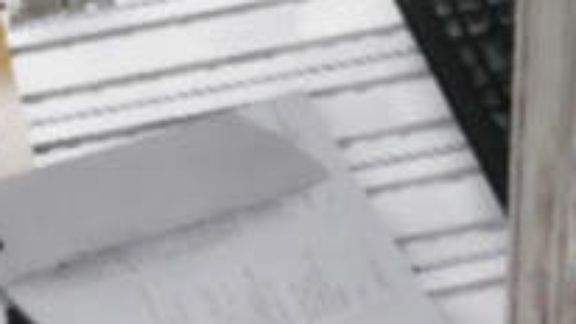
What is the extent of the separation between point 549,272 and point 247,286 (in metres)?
0.25

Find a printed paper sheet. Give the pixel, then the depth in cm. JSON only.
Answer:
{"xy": [267, 303], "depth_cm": 141.5}

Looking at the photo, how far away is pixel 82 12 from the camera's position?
158.3cm

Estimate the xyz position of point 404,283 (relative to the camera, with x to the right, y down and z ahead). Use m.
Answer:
(0.060, 0.063, 1.411)

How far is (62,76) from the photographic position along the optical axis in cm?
154.7

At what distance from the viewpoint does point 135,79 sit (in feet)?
5.08

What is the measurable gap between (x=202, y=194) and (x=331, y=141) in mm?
80

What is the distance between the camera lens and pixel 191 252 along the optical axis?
4.735ft

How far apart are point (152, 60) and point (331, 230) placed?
6.93 inches

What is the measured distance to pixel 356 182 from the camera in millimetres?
1465

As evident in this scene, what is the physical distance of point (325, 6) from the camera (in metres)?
1.58

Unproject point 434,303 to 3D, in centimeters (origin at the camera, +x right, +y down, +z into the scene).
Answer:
(7.6, 7.3, 141.7)

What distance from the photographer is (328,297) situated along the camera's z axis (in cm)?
141.3

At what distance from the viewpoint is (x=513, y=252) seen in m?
1.23
